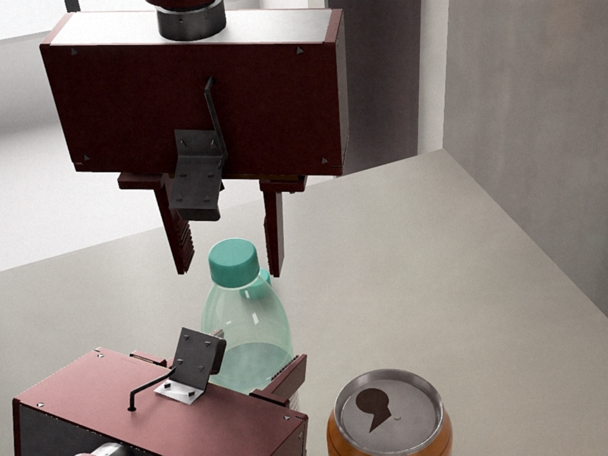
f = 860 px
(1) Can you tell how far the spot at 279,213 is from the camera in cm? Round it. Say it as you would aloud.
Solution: fifty-four centimetres
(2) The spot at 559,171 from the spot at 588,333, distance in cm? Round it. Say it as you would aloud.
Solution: forty-nine centimetres
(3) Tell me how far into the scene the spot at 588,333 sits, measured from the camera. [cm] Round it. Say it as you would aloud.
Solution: seventy-eight centimetres
